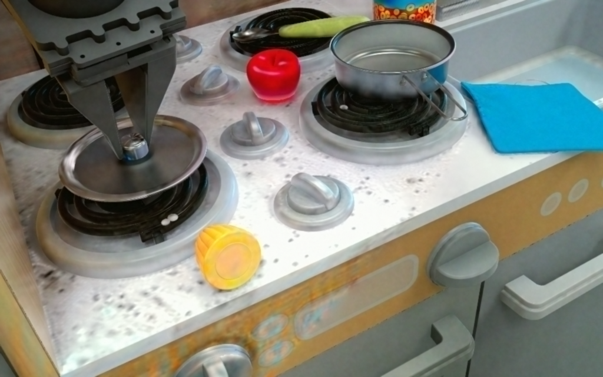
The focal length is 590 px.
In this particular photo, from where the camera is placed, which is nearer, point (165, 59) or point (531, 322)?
point (165, 59)

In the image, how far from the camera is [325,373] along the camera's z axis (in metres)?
0.43

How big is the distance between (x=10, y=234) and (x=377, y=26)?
1.095ft

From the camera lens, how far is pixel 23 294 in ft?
0.95

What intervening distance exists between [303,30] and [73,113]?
0.714 ft

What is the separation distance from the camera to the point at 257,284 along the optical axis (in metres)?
0.35

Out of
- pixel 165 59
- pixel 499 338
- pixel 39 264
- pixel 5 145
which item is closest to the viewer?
pixel 165 59

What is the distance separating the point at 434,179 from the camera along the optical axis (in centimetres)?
41.0

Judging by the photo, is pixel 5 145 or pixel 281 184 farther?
pixel 5 145

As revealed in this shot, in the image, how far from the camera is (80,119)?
47.9cm

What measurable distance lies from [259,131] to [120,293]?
0.16 m

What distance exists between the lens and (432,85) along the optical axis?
1.485 feet

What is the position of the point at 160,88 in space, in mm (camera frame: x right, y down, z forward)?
(-85, -60, 356)

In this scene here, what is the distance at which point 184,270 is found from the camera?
1.178 feet

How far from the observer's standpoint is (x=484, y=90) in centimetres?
49.0

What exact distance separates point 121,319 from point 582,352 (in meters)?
0.56

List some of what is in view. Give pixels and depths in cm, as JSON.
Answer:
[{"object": "silver pot", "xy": [403, 55], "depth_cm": 51.6}, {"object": "stove knob", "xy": [218, 80], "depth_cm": 52.4}, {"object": "oven knob", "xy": [470, 251], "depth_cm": 42.7}, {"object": "blue cloth", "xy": [546, 119], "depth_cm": 44.4}]

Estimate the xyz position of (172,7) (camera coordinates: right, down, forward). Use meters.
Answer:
(-0.073, -0.102, 0.333)
